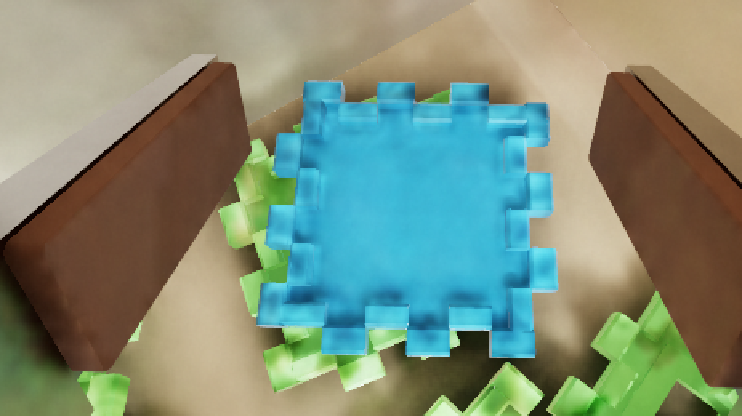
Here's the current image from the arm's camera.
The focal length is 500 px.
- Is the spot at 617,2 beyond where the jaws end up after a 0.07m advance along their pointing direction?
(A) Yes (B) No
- B
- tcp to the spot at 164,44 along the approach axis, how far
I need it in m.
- 0.016m
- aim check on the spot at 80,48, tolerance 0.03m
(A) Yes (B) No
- B
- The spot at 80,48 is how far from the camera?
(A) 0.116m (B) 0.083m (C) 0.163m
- B
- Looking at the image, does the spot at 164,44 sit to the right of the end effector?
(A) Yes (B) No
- B
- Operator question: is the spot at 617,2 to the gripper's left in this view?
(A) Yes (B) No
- B
